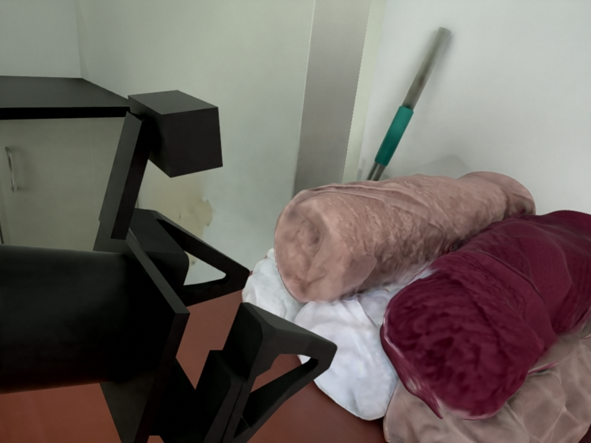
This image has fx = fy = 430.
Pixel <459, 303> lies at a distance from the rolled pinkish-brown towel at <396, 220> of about 5.4 in.
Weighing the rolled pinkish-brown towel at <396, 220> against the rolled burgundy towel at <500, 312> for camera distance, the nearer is the rolled burgundy towel.
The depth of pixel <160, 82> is 45.6 in.
